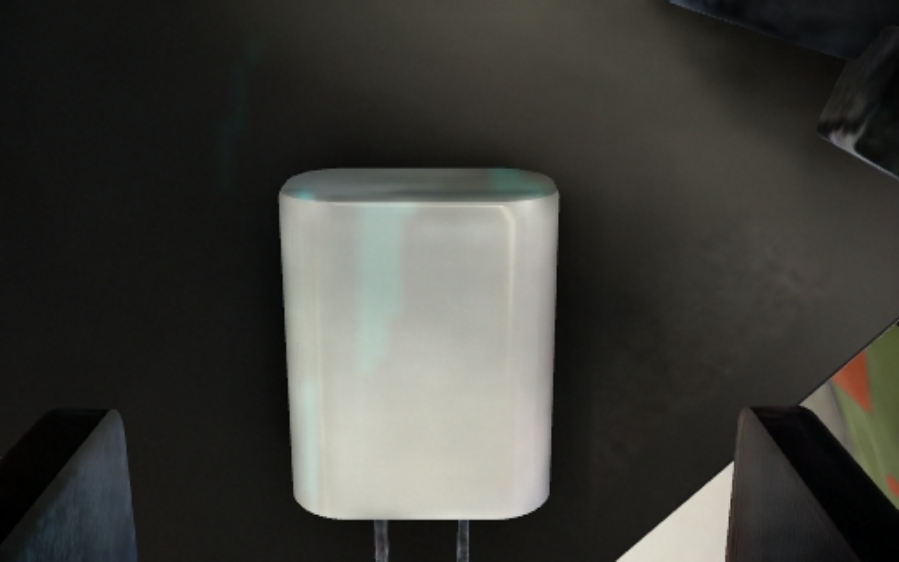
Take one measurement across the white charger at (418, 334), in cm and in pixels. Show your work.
Physical span ≈ 5.0 cm
Edge pixels: (418, 168), (418, 519)
Span in the image = 519 - 168 = 351 px
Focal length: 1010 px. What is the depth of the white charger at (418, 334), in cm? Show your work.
Depth = focal length × physical span / span in the image = 1010 × 5.0 / 351 = 14.4 cm
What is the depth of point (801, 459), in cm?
8.9
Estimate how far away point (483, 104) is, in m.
0.152
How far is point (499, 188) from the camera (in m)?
0.138
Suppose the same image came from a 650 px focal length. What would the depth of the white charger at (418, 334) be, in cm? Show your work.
Depth = focal length × physical span / span in the image = 650 × 5.0 / 351 = 9.3 cm
